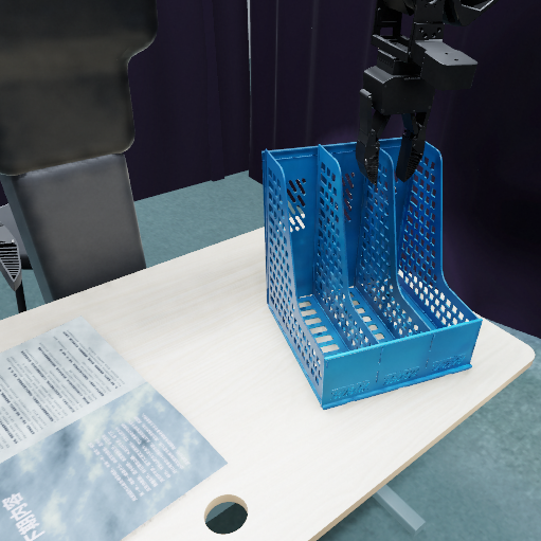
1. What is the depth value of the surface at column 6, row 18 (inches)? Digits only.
28.2
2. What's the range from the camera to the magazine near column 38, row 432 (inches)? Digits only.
27.1
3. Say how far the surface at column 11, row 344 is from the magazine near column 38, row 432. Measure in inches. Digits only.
8.0
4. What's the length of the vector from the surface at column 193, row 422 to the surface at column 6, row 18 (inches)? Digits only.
21.8
